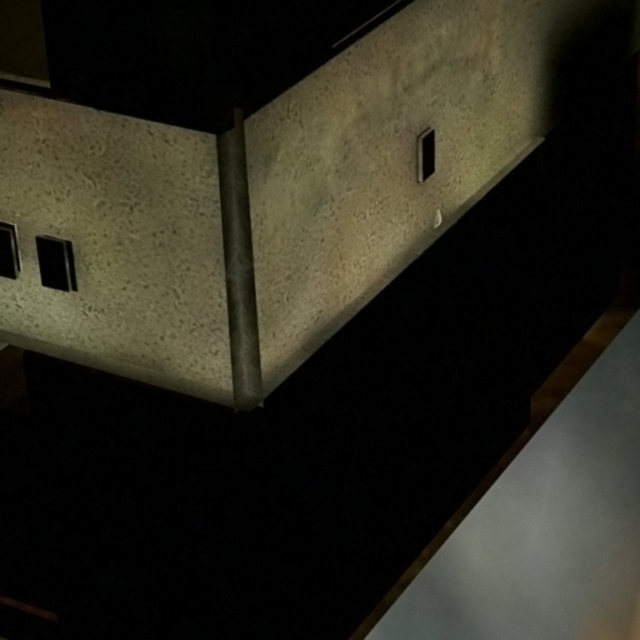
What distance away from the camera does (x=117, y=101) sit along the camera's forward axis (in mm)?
3571

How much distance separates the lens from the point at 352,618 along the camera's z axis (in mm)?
4478

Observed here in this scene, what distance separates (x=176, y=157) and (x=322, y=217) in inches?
16.59

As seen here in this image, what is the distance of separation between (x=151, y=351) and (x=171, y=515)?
38.7cm

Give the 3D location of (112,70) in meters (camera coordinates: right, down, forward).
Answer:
(-0.383, -0.461, 3.543)

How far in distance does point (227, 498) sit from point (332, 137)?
771mm

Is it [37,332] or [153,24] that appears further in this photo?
[37,332]

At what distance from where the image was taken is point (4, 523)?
14.322 ft

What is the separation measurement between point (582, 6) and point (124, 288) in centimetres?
169.4

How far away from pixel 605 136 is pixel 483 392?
88.3cm

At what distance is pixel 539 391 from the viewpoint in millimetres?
5414

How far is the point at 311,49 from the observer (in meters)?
3.71

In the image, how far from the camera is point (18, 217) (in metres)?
3.91

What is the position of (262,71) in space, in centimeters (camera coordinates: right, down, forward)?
(-10.8, -46.2, 356.1)

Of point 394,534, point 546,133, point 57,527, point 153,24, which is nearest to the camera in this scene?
point 153,24

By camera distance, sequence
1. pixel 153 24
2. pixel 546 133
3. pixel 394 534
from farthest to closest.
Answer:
pixel 546 133 → pixel 394 534 → pixel 153 24

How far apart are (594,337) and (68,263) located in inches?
87.35

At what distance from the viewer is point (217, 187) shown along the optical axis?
141.88 inches

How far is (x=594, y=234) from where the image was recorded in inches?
212.46

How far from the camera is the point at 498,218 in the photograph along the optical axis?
15.544 ft

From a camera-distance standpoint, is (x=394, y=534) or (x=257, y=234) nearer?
(x=257, y=234)

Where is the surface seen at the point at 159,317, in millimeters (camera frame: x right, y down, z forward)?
(-321, -4, 3836)

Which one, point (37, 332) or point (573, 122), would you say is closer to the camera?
point (37, 332)
